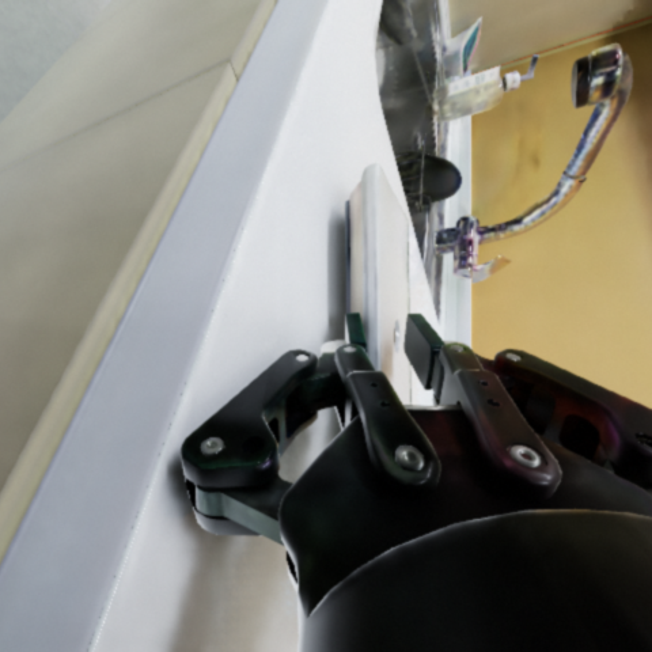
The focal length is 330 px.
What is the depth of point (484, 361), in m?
0.127
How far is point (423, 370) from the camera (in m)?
0.144
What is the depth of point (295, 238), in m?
0.146
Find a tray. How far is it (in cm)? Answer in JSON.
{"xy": [355, 247], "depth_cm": 17.2}
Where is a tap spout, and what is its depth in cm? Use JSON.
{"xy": [613, 68], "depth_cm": 39.9}
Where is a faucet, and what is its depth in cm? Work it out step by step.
Location: (453, 239)
Endpoints: (434, 247), (477, 247)
Span in the image = 477 − 434 = 43 px
Actual span ≈ 7.9 cm
Distance from the camera = focal length × actual span ÷ span in the image = 330 × 7.9 ÷ 43 = 60.6 cm
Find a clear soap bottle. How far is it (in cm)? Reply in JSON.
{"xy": [473, 87], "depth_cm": 76.9}
